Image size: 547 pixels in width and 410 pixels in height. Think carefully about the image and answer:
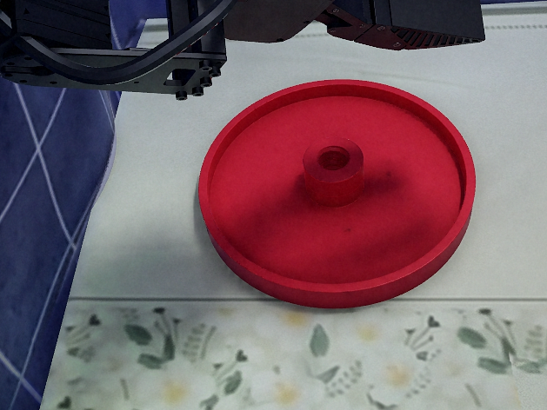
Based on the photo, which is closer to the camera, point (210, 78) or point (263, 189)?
point (210, 78)

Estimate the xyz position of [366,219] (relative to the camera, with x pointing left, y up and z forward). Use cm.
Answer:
(-6.5, -1.0, 50.7)

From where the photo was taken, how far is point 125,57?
0.286 metres

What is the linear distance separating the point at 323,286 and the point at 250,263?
0.170 feet

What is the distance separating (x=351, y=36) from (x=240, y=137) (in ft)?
0.599

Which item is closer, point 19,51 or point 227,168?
point 19,51

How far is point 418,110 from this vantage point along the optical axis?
55.6 cm

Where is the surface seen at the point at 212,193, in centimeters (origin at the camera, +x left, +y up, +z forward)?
(4.5, 0.9, 53.7)

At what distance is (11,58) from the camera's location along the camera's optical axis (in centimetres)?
27.5

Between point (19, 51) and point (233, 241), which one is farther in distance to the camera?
point (233, 241)

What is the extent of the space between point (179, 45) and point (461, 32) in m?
0.212

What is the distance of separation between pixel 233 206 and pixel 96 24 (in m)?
0.252

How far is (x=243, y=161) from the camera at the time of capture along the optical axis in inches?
21.78

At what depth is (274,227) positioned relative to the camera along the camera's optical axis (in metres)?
0.512

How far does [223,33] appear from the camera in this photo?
0.302 meters

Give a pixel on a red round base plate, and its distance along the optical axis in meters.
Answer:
[397,191], 0.519 meters

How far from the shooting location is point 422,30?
40.4 centimetres

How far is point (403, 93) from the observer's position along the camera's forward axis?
56.1 centimetres
